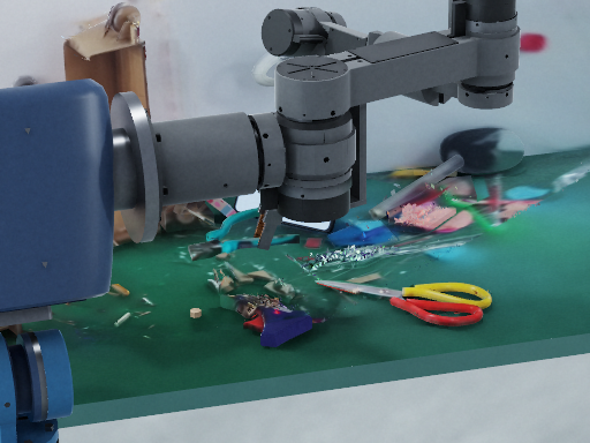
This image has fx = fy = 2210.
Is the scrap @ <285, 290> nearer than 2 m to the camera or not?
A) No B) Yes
A
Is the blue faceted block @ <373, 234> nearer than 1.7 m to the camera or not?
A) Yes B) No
B
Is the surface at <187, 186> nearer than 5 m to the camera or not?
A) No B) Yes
B
